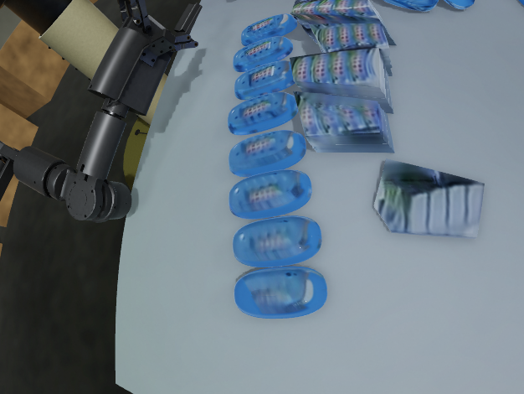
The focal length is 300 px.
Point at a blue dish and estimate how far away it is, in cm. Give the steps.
Location: (288, 285)
Endpoints: (280, 266), (280, 318)
Span in pixels = 318 - 266 = 52 px
Real span ≈ 5.9 cm
Depth = focal length × real span / span in pixels = 300 × 5.9 / 52 = 34.0 cm
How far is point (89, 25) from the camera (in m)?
0.535
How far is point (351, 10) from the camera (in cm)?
36.3
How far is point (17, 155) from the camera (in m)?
0.355
